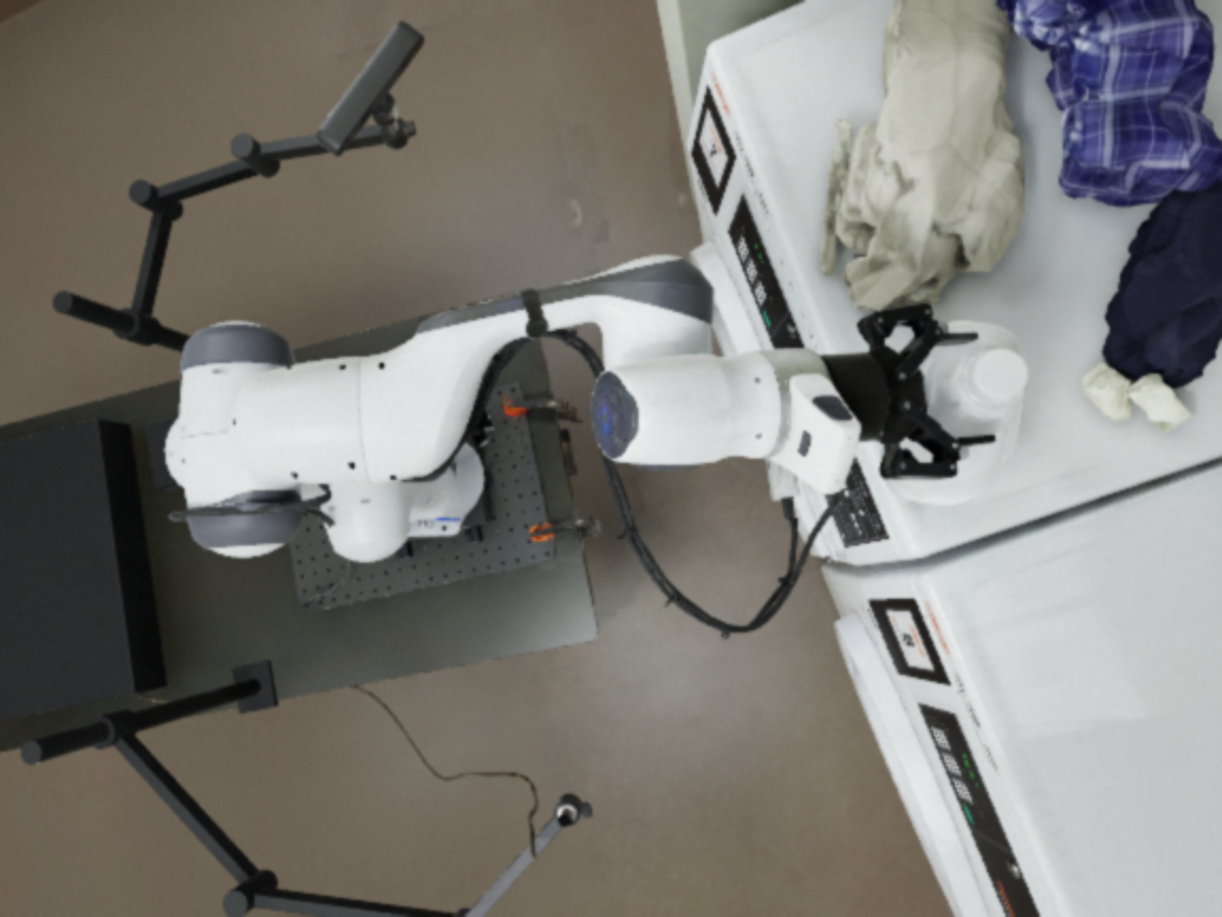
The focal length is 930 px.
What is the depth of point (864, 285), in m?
1.067
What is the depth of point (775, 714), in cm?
216.3
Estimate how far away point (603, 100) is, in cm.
237.4
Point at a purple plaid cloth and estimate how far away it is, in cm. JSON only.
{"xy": [1100, 64], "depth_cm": 91.9}
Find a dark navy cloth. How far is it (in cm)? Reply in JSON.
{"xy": [1178, 262], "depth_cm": 93.1}
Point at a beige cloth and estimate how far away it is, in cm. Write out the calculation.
Location: (934, 209)
Edges: (832, 156), (1022, 156)
Span in pixels = 1022 - 832 = 190 px
Physical span ≈ 20.3 cm
Depth = focal length * physical span / span in pixels = 930 * 20.3 / 190 = 99.4 cm
